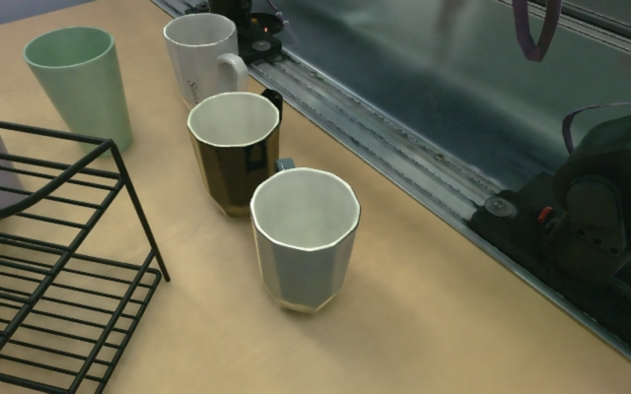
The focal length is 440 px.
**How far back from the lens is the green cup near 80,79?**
442 mm

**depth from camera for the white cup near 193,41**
566 mm

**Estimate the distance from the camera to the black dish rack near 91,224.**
279 mm

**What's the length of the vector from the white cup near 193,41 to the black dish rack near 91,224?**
359 mm

